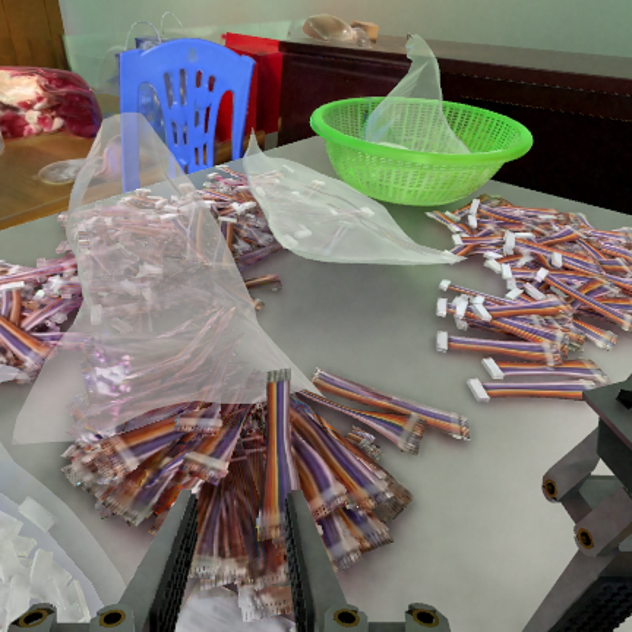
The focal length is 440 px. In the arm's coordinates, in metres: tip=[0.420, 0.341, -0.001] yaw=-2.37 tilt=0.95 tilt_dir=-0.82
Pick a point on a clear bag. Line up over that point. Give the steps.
Clear bag: at (139, 217)
Where the gripper would land: (239, 578)
Gap right in the picture ~ -0.083 m
Gap up in the picture ~ 0.207 m
Picture right, in the arm's axes = (cos(yaw), sin(yaw)) = (cos(-2.37), sin(-2.37)) = (-0.717, -0.697)
Picture up, in the arm's axes = (-sin(yaw), cos(yaw)) = (0.697, -0.717)
Move = gap right * picture right + gap up * picture up = -0.083 * (-0.717, -0.697) + 0.207 * (0.697, -0.717) = (0.204, -0.091) m
New position = tip + move = (0.420, 0.341) + (0.204, -0.091) = (0.624, 0.250) m
Length of the move = sqrt(0.204**2 + (-0.091)**2) = 0.223 m
Lined up before moving (within 0.02 m)? 0.223 >= 0.02, so no
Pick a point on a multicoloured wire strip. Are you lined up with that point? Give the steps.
Multicoloured wire strip: at (278, 448)
Where the gripper would land: (239, 578)
Gap right in the picture ~ 0.020 m
Gap up in the picture ~ 0.059 m
Picture right, in the arm's axes = (cos(yaw), sin(yaw)) = (cos(-2.37), sin(-2.37)) = (-0.717, -0.697)
Picture up, in the arm's axes = (-sin(yaw), cos(yaw)) = (0.697, -0.717)
Move = gap right * picture right + gap up * picture up = 0.020 * (-0.717, -0.697) + 0.059 * (0.697, -0.717) = (0.027, -0.056) m
New position = tip + move = (0.420, 0.341) + (0.027, -0.056) = (0.447, 0.285) m
Length of the move = sqrt(0.027**2 + (-0.056)**2) = 0.062 m
Lined up (within 0.02 m)? 0.062 >= 0.02, so no
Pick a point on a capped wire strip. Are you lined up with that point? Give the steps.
Capped wire strip: at (591, 370)
Where the gripper would land: (239, 578)
Gap right in the picture ~ 0.291 m
Gap up in the picture ~ 0.173 m
Picture right, in the arm's axes = (cos(yaw), sin(yaw)) = (cos(-2.37), sin(-2.37)) = (-0.717, -0.697)
Picture up, in the arm's axes = (-sin(yaw), cos(yaw)) = (0.697, -0.717)
Move = gap right * picture right + gap up * picture up = 0.291 * (-0.717, -0.697) + 0.173 * (0.697, -0.717) = (-0.088, -0.327) m
New position = tip + move = (0.420, 0.341) + (-0.088, -0.327) = (0.332, 0.014) m
Length of the move = sqrt((-0.088)**2 + (-0.327)**2) = 0.339 m
Lined up (within 0.02 m)? 0.339 >= 0.02, so no
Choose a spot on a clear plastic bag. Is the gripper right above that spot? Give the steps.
Clear plastic bag: at (296, 215)
Where the gripper would land: (239, 578)
Gap right in the picture ~ 0.046 m
Gap up in the picture ~ 0.326 m
Picture right, in the arm's axes = (cos(yaw), sin(yaw)) = (cos(-2.37), sin(-2.37)) = (-0.717, -0.697)
Picture up, in the arm's axes = (-sin(yaw), cos(yaw)) = (0.697, -0.717)
Move = gap right * picture right + gap up * picture up = 0.046 * (-0.717, -0.697) + 0.326 * (0.697, -0.717) = (0.194, -0.266) m
New position = tip + move = (0.420, 0.341) + (0.194, -0.266) = (0.614, 0.075) m
Length of the move = sqrt(0.194**2 + (-0.266)**2) = 0.329 m
Lined up (within 0.02 m)? 0.329 >= 0.02, so no
